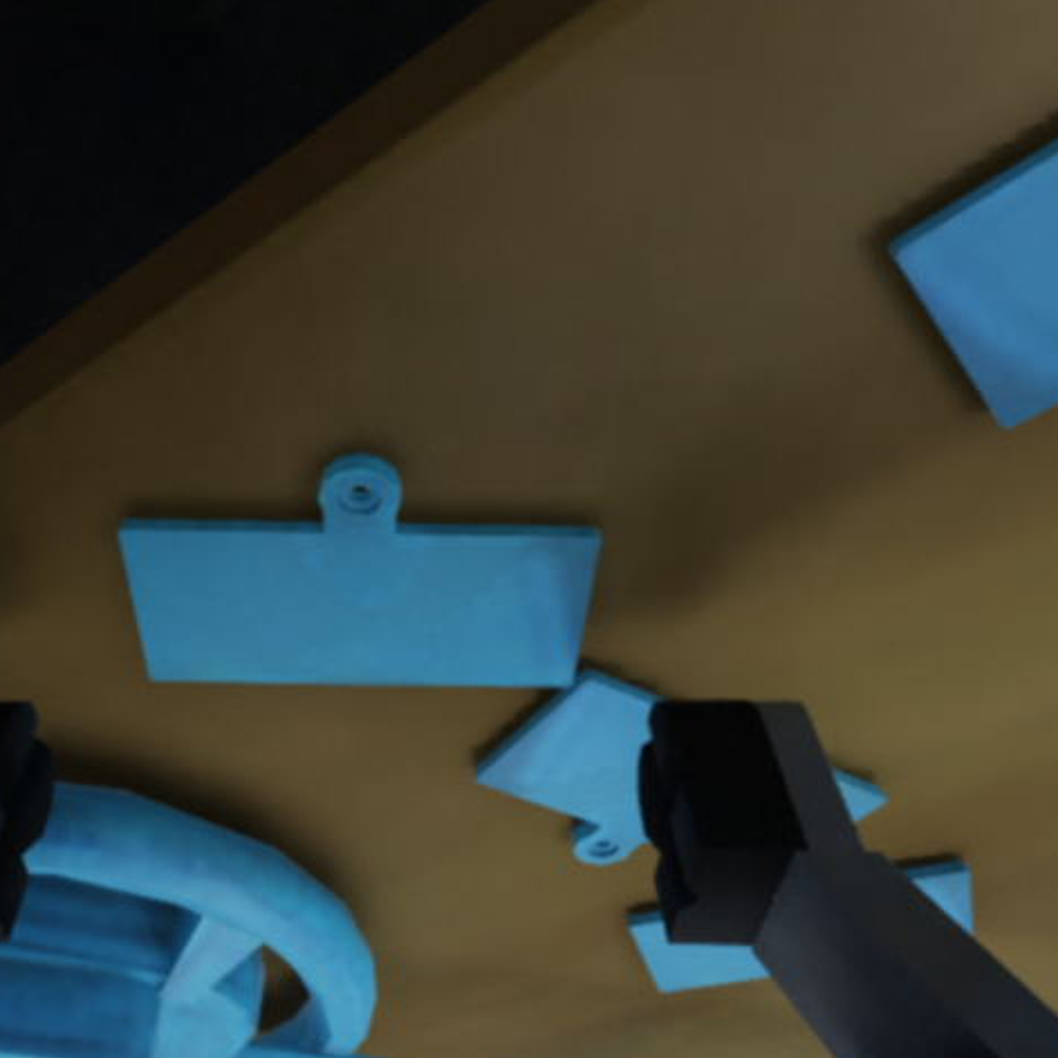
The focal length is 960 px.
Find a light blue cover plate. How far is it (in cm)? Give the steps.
Pixel: (288, 622)
Endpoints: (125, 566), (593, 571)
Apparent size = √((593 - 125)² + (571 - 566)²) = 468 px
True size ≈ 5.2 cm
Depth = focal length · true size / apparent size = 960 · 5.2 / 468 = 10.7 cm
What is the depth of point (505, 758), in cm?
12.8
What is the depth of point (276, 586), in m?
0.11
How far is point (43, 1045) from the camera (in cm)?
12.5
